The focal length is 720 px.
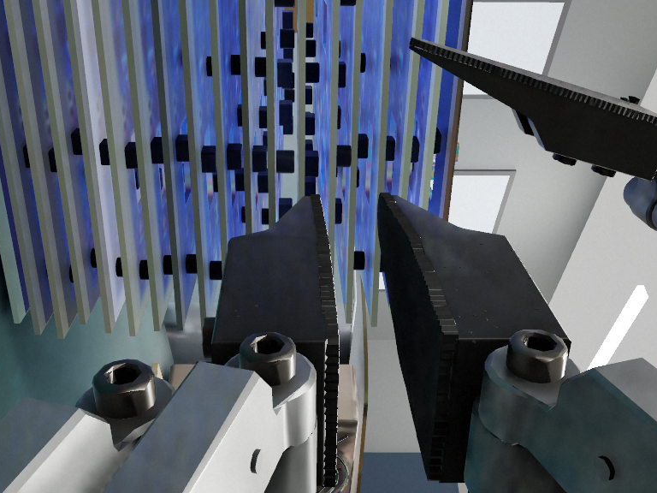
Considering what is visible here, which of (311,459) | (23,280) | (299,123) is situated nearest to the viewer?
(311,459)

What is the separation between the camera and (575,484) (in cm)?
6.1

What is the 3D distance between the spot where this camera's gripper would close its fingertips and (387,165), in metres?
0.093

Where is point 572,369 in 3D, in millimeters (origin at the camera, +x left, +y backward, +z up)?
(-23, -70, -12)

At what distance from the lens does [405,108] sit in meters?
0.189

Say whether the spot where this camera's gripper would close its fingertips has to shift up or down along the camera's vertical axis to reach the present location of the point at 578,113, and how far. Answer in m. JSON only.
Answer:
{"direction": "up", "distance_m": 0.021}

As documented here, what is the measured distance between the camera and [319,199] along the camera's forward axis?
0.411 feet

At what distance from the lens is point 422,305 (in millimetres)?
89

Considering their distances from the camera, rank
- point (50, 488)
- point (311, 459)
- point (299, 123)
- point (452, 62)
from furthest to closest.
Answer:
point (299, 123) → point (452, 62) → point (311, 459) → point (50, 488)

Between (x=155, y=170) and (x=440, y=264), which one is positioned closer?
(x=440, y=264)

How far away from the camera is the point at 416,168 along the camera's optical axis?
21.3cm

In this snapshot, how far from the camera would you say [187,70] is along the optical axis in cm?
17.1

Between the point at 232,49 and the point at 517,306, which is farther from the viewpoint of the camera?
the point at 232,49

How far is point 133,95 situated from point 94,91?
0.017 metres

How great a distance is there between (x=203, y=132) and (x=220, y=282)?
0.260 metres

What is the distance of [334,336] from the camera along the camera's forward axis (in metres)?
0.076

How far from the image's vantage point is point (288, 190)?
18.82 inches

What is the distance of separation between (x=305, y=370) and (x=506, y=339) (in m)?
0.023

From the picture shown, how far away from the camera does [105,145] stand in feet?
0.619

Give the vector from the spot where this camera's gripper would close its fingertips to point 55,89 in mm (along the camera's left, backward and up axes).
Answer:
(70, -39, 31)

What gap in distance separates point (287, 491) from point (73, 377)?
220 mm

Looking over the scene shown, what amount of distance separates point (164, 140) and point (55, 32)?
37 millimetres

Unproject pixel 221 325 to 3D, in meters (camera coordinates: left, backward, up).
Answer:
(0.012, -0.077, -0.009)

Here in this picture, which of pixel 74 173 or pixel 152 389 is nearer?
pixel 152 389

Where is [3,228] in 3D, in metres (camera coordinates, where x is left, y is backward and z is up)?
(0.088, -0.191, 0.005)

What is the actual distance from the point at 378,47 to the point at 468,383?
13.1 cm

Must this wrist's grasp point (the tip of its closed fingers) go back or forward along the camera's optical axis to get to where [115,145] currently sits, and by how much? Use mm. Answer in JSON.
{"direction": "forward", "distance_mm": 43}
